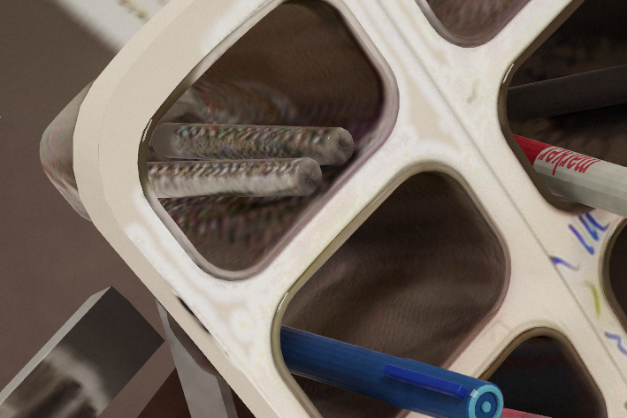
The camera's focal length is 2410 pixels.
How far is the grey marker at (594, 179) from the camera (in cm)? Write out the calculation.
Real size ≈ 1.4 cm
Opposite edges: (587, 205), (600, 160)
Size in pixels = sqrt((600 - 587)^2 + (205 - 160)^2) = 47 px
Depth = focal length * real size / size in pixels = 2410 * 1.4 / 47 = 71.8 cm
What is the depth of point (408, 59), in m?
0.696
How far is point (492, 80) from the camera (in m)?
0.715
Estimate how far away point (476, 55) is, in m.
0.710
